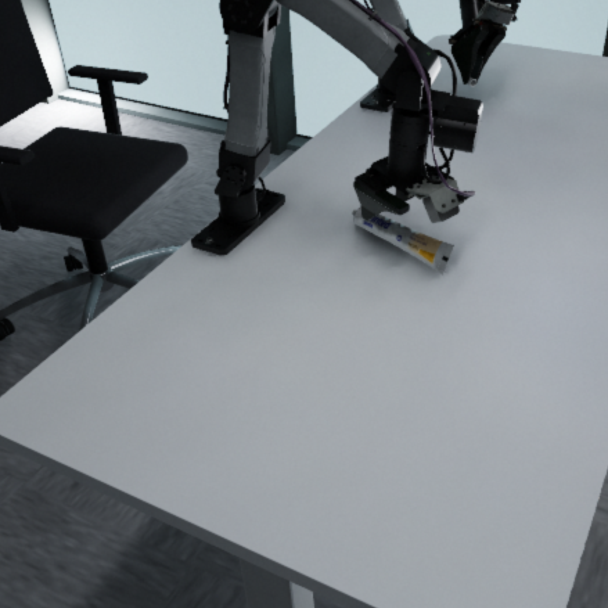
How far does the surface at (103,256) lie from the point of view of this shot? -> 227 cm.
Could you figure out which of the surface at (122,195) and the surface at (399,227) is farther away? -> The surface at (122,195).
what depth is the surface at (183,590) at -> 164 cm.
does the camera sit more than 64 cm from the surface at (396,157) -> Yes.
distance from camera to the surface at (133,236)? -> 277 cm.
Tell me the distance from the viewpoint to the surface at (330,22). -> 105 cm.
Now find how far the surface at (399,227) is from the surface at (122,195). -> 96 cm.
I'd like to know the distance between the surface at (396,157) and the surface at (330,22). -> 21 cm.
